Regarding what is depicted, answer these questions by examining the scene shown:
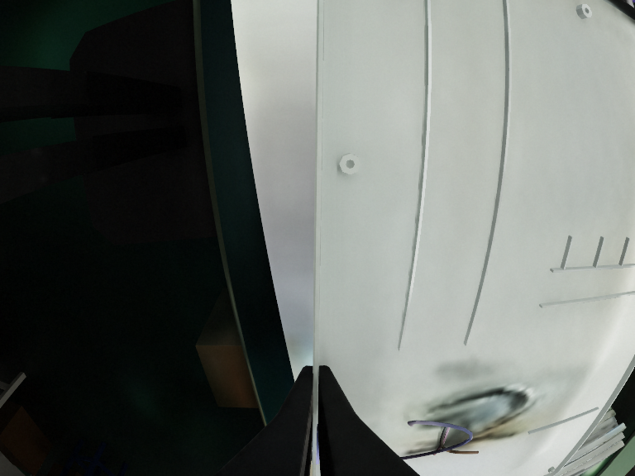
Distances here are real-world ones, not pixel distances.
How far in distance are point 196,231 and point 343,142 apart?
29.71 inches

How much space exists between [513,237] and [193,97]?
735mm

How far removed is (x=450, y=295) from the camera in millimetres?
91

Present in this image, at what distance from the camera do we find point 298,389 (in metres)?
0.080

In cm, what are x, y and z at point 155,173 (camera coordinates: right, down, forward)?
(-40.1, -15.8, 71.0)

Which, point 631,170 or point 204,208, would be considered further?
point 204,208

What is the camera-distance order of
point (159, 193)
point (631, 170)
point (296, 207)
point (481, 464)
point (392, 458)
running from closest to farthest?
point (392, 458) < point (631, 170) < point (481, 464) < point (296, 207) < point (159, 193)

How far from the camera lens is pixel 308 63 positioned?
0.186 metres

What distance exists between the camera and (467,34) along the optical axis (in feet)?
0.216

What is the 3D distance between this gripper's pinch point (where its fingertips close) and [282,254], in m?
0.137

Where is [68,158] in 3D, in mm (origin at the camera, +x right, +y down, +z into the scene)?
(-306, -98, 301)

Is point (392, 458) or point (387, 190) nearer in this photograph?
point (392, 458)

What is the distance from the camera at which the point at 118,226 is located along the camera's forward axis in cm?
75.5

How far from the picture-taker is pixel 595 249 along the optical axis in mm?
87

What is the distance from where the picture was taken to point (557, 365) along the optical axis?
0.346 feet

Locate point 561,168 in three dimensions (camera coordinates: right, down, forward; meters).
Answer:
(0.076, -0.021, 0.077)

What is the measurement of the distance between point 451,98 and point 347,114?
2.8 centimetres

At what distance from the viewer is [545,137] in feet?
0.244

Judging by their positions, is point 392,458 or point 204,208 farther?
point 204,208

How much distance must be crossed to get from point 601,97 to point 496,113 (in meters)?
0.047

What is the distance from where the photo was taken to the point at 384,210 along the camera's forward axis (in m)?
0.082

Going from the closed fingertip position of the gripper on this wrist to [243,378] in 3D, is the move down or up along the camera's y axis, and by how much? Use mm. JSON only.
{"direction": "down", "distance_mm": 353}

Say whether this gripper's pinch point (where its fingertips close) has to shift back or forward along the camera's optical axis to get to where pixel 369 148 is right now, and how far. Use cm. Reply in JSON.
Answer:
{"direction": "back", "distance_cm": 2.6}

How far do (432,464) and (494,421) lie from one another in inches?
1.54

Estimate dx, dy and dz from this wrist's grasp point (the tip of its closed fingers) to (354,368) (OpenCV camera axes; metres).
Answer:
(0.013, -0.004, -0.002)

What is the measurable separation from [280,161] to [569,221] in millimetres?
172

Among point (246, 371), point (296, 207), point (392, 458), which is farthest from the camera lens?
point (246, 371)
